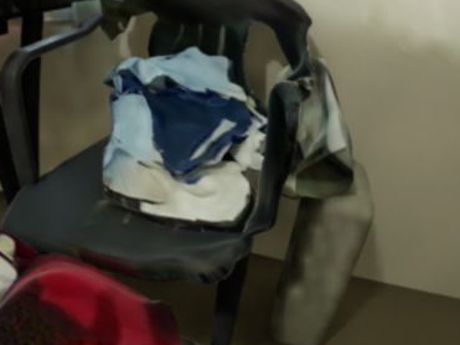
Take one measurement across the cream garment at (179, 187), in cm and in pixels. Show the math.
Physical size ≈ 25.8 cm
Opposite edges: (103, 175), (249, 199)
Size in the image = sqrt((249 - 103)^2 + (199 - 175)^2) = 148 px
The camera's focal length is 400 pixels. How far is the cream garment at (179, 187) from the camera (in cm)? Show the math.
Depth = focal length * physical size / size in the image = 400 * 25.8 / 148 = 69.7 cm
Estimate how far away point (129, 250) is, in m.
0.579
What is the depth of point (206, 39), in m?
0.827
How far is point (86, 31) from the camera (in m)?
0.791
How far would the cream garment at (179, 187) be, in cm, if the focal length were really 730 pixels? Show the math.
Depth = focal length * physical size / size in the image = 730 * 25.8 / 148 = 127.3 cm
